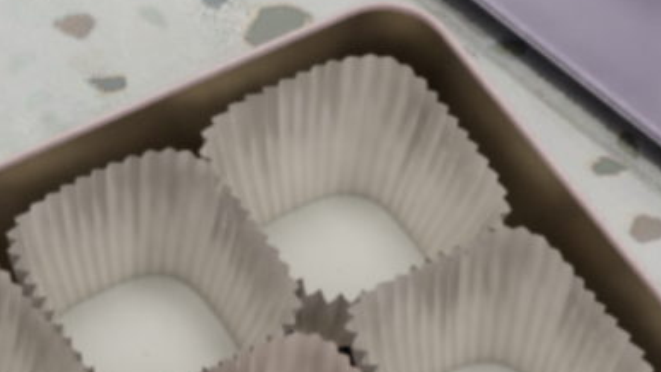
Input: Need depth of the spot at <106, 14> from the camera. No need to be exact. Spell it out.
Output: Thirty-two inches.
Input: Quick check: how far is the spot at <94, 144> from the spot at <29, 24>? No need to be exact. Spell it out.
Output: Three inches.
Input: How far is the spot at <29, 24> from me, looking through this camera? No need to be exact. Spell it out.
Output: Thirty-two inches.
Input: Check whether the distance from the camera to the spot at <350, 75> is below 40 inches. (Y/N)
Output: Y.
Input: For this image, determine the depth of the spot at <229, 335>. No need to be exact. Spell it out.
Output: Thirty inches.
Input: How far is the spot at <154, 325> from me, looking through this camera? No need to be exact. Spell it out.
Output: Thirty inches.
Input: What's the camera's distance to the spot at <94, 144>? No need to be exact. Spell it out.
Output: Twenty-nine inches.
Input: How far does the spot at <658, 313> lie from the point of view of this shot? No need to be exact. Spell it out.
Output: Twenty-eight inches.
